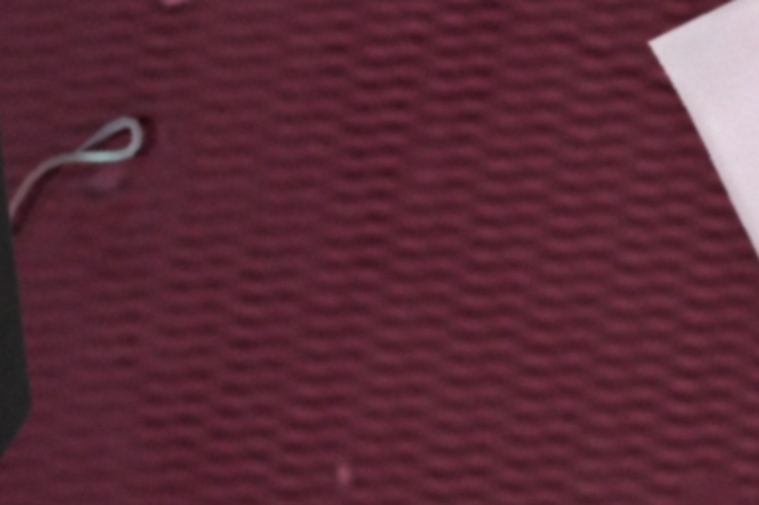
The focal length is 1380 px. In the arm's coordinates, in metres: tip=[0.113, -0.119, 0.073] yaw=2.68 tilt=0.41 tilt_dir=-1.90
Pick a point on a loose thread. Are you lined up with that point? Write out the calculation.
Loose thread: pixel (133, 147)
Where the gripper would land: (608, 203)
Gap right in the picture ≈ -0.065 m
Gap up in the picture ≈ 0.006 m
Picture right, in the arm's axes = (cos(yaw), sin(yaw)) = (cos(2.68), sin(2.68)) = (-0.895, 0.445)
Picture up, in the arm's axes = (-sin(yaw), cos(yaw)) = (-0.445, -0.895)
Move = gap right · picture right + gap up · picture up = -0.065 · (-0.895, 0.445) + 0.006 · (-0.445, -0.895) = (0.056, -0.034) m
Target = tip + move = (0.113, -0.119) + (0.056, -0.034) = (0.169, -0.153) m
Length of the move = √(0.056² + (-0.034)²) = 0.066 m
Lined up (within 0.02 m)? 0.066 ≥ 0.02, so no
